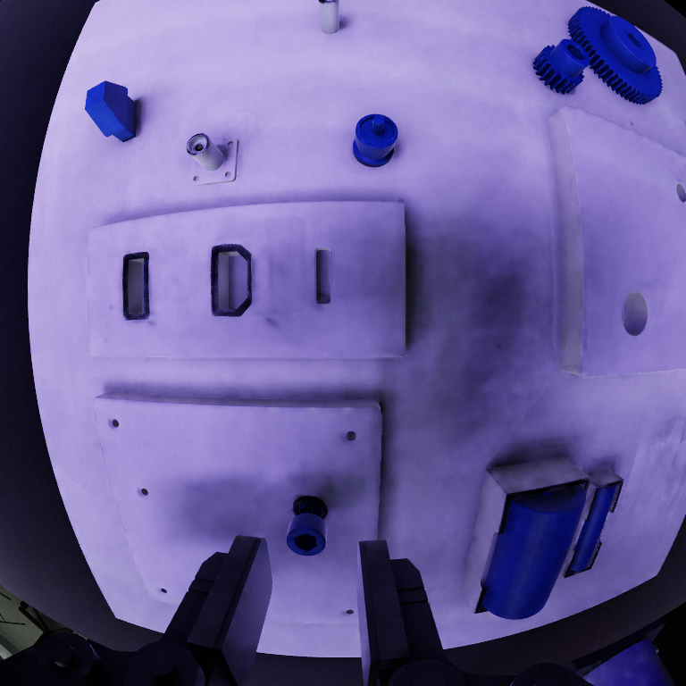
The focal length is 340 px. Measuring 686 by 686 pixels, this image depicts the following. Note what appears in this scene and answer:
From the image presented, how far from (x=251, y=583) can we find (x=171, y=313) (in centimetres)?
8.5

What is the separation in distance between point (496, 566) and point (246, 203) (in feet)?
0.54

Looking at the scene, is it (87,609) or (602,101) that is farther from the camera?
(87,609)

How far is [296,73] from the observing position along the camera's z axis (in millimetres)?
102

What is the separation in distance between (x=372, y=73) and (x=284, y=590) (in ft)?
0.69

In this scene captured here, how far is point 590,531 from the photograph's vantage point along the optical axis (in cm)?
11.1

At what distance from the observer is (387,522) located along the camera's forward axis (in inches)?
4.82

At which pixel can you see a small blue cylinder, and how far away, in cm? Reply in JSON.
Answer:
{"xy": [365, 149], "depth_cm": 9.5}

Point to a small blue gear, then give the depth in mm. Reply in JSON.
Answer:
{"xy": [562, 77], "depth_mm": 90}

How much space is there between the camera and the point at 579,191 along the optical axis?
94 millimetres

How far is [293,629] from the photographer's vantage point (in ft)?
0.43

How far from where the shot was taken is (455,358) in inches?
4.51

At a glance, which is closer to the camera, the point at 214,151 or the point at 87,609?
the point at 214,151

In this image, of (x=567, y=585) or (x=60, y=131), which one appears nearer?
(x=60, y=131)

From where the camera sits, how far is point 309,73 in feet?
0.33

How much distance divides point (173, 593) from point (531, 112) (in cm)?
26.8

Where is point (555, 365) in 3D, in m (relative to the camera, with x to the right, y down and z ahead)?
(0.082, 0.009, 0.115)

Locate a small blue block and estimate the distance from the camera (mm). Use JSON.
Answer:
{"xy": [112, 108], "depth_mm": 83}

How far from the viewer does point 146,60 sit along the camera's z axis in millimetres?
99

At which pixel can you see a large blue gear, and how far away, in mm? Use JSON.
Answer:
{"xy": [623, 81], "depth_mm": 89}

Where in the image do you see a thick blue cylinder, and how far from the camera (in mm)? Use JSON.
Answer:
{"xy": [532, 564], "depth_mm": 92}

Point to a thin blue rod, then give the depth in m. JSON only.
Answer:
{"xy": [594, 529], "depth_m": 0.110}

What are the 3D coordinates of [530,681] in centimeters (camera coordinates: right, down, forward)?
(2.9, 5.2, 2.8)
